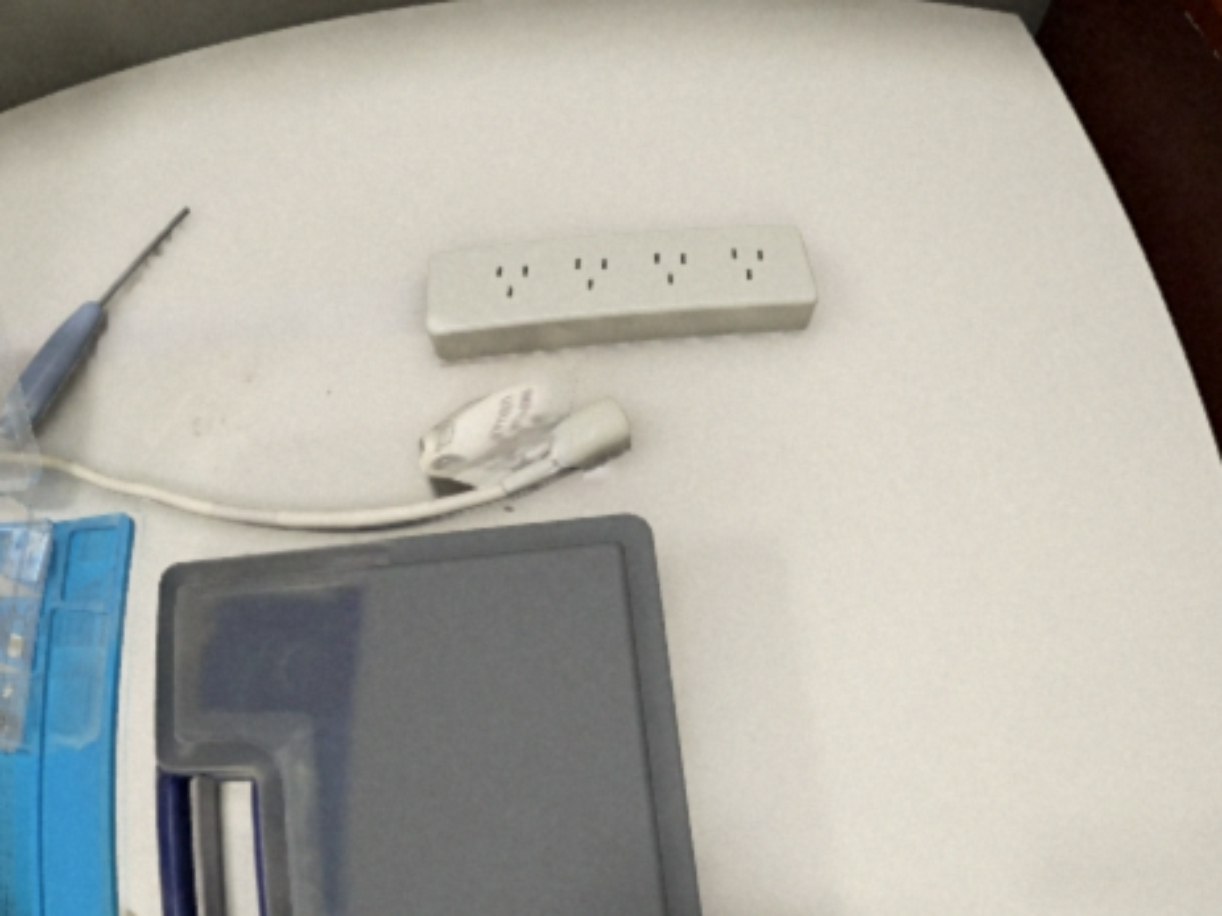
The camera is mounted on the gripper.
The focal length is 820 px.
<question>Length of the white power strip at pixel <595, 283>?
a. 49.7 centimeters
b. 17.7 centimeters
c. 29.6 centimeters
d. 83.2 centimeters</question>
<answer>b.</answer>
